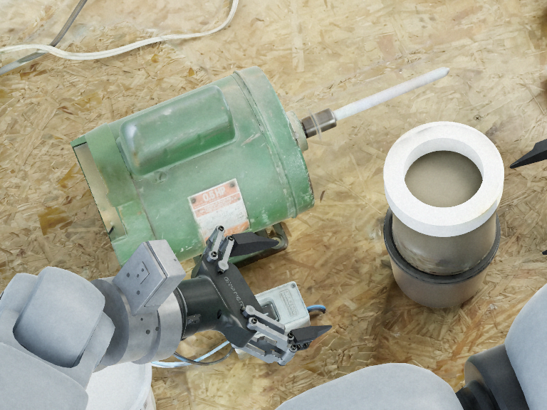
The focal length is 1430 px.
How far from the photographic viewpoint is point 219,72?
5.529 ft

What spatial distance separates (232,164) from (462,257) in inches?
9.82

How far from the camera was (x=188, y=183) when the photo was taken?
144.3cm

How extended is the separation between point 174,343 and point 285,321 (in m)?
0.267

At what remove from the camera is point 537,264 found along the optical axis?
1546mm

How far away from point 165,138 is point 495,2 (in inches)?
19.94

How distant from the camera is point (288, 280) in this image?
1558mm

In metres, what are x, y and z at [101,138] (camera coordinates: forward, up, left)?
(1.468, 0.068, 0.177)

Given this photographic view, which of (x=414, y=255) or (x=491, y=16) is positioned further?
(x=491, y=16)

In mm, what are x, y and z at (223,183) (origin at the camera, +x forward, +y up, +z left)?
(1448, 22, 50)

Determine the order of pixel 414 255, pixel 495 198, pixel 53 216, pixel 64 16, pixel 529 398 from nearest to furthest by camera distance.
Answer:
pixel 529 398 → pixel 495 198 → pixel 414 255 → pixel 53 216 → pixel 64 16

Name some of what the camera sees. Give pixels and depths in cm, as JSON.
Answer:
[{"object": "white cable", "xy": [113, 51], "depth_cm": 168.7}, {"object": "white ring", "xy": [456, 132], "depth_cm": 138.2}, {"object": "motor shaft", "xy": [315, 122], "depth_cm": 152.3}, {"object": "dark grey cable", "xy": [79, 8], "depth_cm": 171.1}]

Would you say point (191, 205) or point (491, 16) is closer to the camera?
point (191, 205)

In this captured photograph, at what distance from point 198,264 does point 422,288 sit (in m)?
0.274

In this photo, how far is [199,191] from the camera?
1.446 meters

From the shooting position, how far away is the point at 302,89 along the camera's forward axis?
1.667 m

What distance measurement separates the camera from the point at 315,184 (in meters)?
1.609

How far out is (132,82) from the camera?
5.537ft
